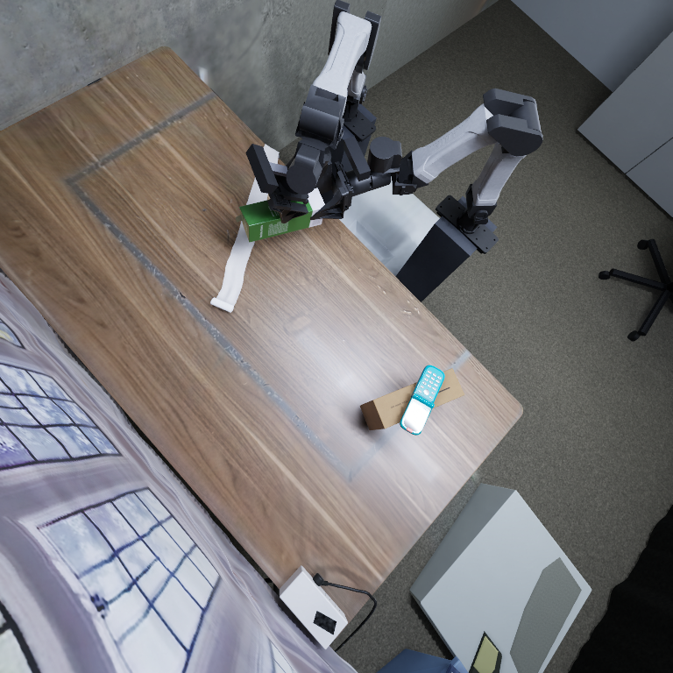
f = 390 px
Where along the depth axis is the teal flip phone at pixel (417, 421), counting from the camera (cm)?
82.9
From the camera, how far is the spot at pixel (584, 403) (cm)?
202.5
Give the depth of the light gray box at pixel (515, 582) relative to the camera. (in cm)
153.8
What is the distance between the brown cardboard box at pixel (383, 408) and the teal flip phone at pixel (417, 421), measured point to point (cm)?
7.5
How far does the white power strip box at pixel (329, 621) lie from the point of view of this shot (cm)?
81.5
